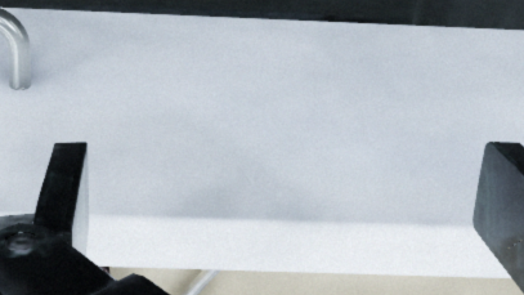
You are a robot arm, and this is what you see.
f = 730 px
Check whether the end effector's approach axis comes within 0.037 meters of point (x=470, y=259). Write 1 for yes and 0 for no.
0
Say how far the tool tip is from point (x=289, y=254). Measure in m.
0.046
Work out how far left or right point (x=211, y=108) is from the claw. Measure in m. Use signs: + is right.
-0.007
What's the approach-axis offset to point (x=470, y=259) from the fingertips? Measure in m.
0.020
